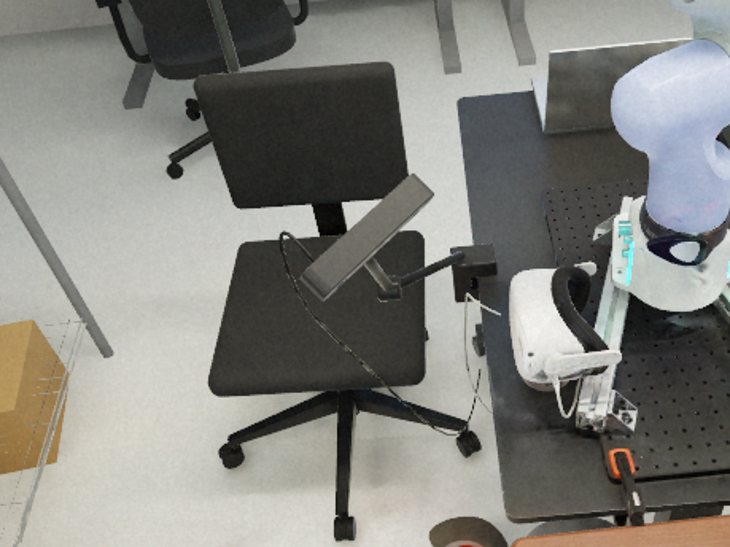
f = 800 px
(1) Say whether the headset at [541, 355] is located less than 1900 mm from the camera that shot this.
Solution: yes
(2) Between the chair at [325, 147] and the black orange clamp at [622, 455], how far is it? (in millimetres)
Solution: 972 mm
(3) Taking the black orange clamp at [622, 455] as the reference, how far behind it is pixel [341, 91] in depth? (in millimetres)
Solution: 617 mm
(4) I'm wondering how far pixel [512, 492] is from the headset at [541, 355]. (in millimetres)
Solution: 187 mm
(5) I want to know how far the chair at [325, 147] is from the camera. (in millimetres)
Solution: 1726 mm
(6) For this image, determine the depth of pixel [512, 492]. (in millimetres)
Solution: 1033 mm
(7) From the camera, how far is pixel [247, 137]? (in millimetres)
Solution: 1721 mm
